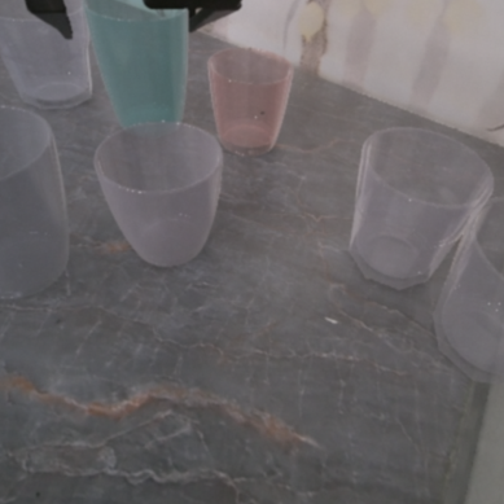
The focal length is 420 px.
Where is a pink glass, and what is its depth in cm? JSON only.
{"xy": [266, 86], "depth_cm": 34.2}
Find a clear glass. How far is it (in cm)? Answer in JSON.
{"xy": [489, 325], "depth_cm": 22.0}
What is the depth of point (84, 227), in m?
0.308
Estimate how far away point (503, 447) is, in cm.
24.9
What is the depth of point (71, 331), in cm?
24.8
